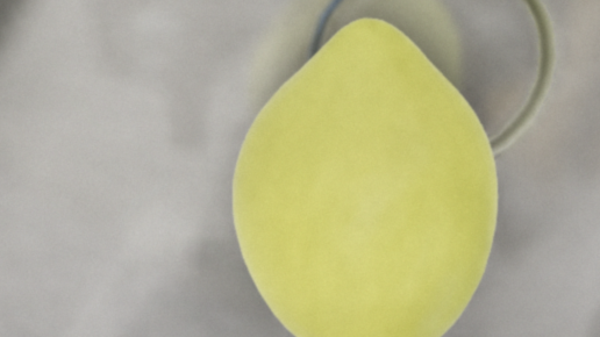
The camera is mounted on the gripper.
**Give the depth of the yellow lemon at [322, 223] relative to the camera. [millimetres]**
Depth: 119 mm.

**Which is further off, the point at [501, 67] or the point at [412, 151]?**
The point at [501, 67], it's more distant.

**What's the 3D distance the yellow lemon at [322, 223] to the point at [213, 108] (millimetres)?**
Roughly 41 mm in a straight line.

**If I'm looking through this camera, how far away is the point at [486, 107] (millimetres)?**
Depth: 151 mm.

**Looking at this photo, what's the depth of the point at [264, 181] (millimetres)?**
About 125 mm from the camera.

